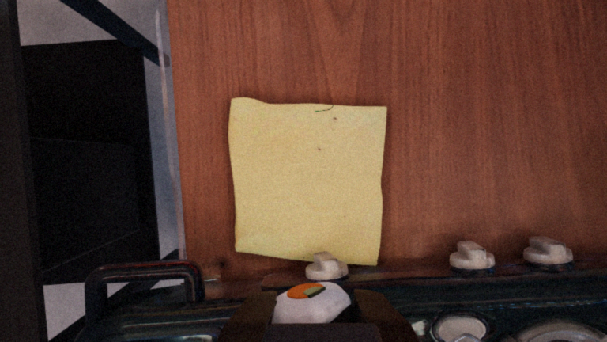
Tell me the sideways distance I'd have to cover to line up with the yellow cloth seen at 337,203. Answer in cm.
1.8 cm right
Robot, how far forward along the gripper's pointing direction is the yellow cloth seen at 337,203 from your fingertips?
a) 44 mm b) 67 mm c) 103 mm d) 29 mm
c
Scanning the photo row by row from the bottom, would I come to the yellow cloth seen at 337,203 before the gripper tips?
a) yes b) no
b
